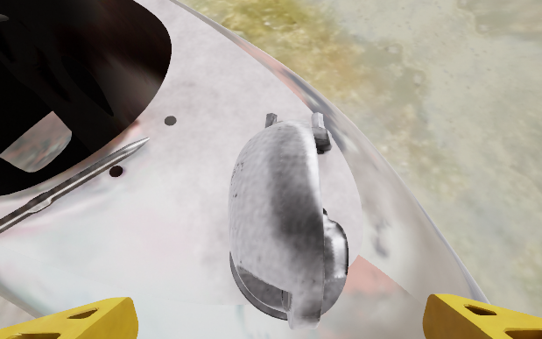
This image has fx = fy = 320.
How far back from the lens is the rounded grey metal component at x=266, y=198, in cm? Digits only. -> 13.0
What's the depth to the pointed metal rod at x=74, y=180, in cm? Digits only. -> 19.0
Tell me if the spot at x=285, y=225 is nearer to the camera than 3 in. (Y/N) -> N.
